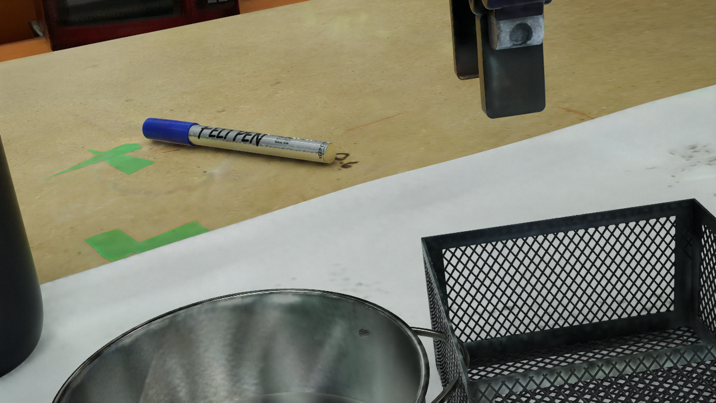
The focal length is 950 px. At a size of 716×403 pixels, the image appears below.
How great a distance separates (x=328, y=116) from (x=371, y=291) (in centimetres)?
28.3

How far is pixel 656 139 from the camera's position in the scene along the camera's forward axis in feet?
1.925

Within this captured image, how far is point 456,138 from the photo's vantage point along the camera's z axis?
64.2cm

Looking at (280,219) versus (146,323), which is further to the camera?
(280,219)

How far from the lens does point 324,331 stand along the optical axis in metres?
0.352

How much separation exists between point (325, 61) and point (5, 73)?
13.30 inches

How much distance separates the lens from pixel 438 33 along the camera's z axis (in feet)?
2.974

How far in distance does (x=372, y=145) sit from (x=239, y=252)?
0.176 meters

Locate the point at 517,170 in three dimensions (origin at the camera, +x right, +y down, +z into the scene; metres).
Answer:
(0.094, -0.018, 0.563)

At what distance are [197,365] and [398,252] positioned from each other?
16.3cm

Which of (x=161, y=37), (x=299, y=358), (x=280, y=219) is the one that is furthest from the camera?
(x=161, y=37)

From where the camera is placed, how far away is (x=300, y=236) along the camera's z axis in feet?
1.680

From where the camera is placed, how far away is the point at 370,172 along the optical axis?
605 millimetres

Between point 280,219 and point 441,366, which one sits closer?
point 441,366

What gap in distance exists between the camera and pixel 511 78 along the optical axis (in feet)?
1.084

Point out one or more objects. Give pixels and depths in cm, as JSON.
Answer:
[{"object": "blue capped marker pen", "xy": [273, 143], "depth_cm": 63.9}, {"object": "black mesh basket", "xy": [704, 346], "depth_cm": 28.1}]

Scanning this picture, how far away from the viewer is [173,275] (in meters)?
0.488

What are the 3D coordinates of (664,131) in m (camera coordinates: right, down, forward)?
(0.191, -0.043, 0.594)
